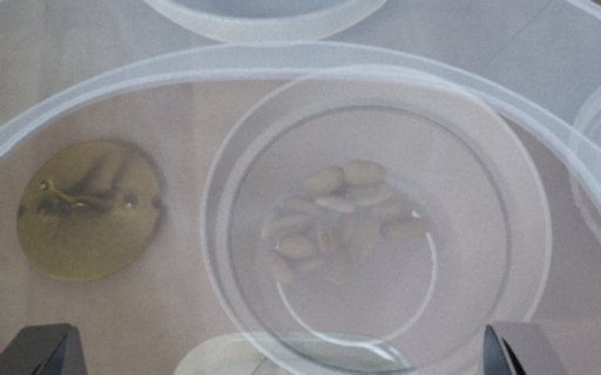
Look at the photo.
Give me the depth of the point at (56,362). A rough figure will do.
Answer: 7 centimetres.
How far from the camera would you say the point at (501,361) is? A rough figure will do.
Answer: 7 centimetres.
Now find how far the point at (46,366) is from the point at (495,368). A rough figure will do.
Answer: 6 centimetres.
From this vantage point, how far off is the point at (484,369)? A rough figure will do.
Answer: 7 centimetres.
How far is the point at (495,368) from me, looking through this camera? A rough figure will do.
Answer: 7 centimetres.
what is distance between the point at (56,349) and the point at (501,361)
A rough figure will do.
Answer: 6 centimetres.
